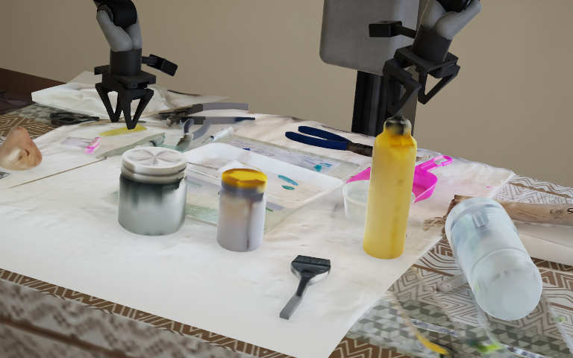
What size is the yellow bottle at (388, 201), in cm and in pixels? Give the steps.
Real size ≈ 20.3 cm
Endpoints: (381, 258), (398, 124)
Apparent size = √((398 - 381)² + (258 - 124)²) = 135 px
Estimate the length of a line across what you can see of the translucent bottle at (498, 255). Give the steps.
Real size ≈ 9.0 cm
Endpoints: (464, 273), (522, 244)
Apparent size = √((522 - 464)² + (273 - 244)²) = 65 px
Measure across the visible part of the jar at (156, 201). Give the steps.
Real size ≈ 10.0 cm
Endpoints: (118, 199), (186, 203)
Apparent size = √((186 - 118)² + (203 - 199)²) = 68 px
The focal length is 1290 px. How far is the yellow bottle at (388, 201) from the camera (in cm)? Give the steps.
Distance from the camera = focal length · real size / apparent size = 1290 · 20.3 / 135 = 194.0 cm
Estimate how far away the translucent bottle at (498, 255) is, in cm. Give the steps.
Distance from the camera = focal length · real size / apparent size = 1290 · 9.0 / 65 = 178.6 cm
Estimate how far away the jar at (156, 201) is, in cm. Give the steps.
Distance from the camera = focal length · real size / apparent size = 1290 · 10.0 / 68 = 189.7 cm
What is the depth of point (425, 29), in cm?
203.9
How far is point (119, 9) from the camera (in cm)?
226.5
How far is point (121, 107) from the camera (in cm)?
236.0
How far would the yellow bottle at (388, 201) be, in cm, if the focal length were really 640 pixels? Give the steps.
Distance from the camera = focal length · real size / apparent size = 640 · 20.3 / 135 = 96.2 cm
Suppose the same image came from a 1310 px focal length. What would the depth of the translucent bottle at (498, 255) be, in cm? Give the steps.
Distance from the camera = focal length · real size / apparent size = 1310 · 9.0 / 65 = 181.4 cm
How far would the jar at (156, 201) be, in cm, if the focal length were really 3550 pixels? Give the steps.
Distance from the camera = focal length · real size / apparent size = 3550 · 10.0 / 68 = 522.1 cm
